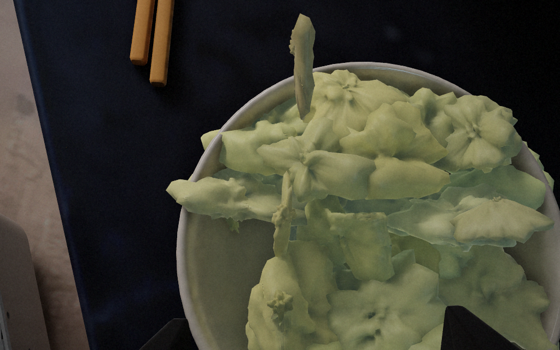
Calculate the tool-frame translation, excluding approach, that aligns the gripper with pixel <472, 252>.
Right: 61 millimeters and down: 48 millimeters
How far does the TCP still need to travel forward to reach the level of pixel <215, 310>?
76 millimeters
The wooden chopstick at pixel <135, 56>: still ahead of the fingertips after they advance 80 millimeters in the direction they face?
Yes
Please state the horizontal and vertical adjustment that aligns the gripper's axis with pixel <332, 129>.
Right: 8 millimeters and up: 4 millimeters
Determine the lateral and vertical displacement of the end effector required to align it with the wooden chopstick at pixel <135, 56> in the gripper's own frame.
Left: 71 millimeters and up: 6 millimeters
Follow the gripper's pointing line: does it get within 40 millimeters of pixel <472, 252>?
No
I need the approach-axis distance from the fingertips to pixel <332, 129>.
90 millimeters
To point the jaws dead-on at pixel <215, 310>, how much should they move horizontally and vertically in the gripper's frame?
Left: 31 millimeters and down: 58 millimeters
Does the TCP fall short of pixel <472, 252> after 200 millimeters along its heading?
No
